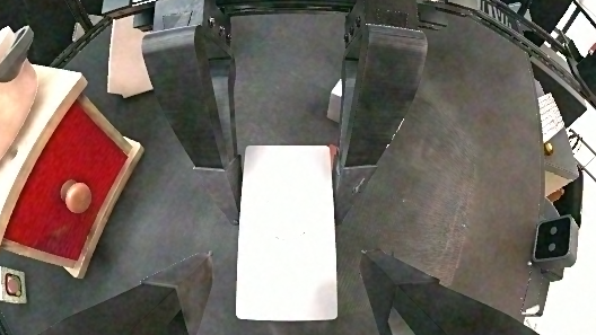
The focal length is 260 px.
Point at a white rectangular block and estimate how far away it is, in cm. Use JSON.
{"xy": [271, 279], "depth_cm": 8.4}
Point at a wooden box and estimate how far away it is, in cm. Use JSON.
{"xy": [49, 219], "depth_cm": 13.2}
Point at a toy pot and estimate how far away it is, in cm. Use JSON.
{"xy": [12, 90], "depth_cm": 9.5}
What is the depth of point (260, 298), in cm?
8.0
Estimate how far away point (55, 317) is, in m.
0.146
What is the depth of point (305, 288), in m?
0.082
